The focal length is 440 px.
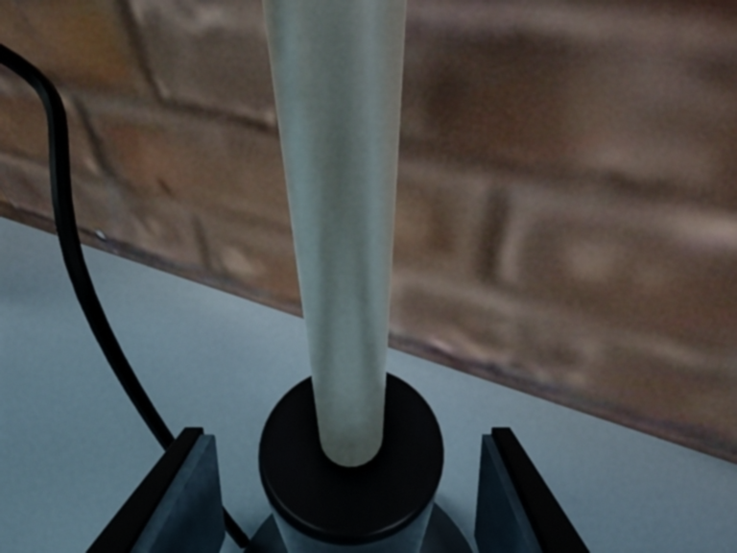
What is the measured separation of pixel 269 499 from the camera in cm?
7.2

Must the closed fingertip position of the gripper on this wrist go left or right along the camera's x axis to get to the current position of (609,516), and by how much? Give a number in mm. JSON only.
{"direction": "right", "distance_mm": 109}

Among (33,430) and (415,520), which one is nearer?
(415,520)

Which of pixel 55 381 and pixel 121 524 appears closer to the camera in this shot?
pixel 121 524

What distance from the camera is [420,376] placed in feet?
0.80

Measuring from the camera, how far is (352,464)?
0.242ft

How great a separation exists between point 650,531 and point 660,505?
0.01 meters

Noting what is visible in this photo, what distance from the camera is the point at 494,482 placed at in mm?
89

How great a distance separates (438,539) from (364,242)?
0.512 feet

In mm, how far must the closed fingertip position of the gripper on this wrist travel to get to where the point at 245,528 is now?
112

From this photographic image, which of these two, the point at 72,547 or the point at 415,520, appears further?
the point at 72,547

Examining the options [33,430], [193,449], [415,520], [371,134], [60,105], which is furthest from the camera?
[33,430]

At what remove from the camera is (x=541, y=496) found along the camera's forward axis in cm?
7.9

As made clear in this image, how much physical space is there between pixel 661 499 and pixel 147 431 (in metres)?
0.24

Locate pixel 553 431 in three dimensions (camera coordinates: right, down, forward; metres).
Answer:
(0.092, 0.077, 0.220)

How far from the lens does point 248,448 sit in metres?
0.21

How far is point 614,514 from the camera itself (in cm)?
19.2

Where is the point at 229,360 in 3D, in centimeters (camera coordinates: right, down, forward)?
(-7.9, 4.8, 25.2)

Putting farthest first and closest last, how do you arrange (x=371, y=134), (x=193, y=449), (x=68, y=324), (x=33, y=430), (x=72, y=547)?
(x=68, y=324), (x=33, y=430), (x=72, y=547), (x=193, y=449), (x=371, y=134)

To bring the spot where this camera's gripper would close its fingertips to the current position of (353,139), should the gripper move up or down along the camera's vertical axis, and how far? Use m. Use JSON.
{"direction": "up", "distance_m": 0.060}

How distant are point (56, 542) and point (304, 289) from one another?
21.0 cm

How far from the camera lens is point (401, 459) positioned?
76 millimetres

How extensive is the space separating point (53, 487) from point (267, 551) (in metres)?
0.11

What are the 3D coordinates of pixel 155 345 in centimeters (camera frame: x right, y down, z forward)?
(-12.5, 4.0, 26.0)

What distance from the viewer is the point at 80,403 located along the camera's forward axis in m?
0.23

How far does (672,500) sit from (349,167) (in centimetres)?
23.5

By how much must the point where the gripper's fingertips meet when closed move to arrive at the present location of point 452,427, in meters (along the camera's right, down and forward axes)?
(0.047, 0.027, 0.119)
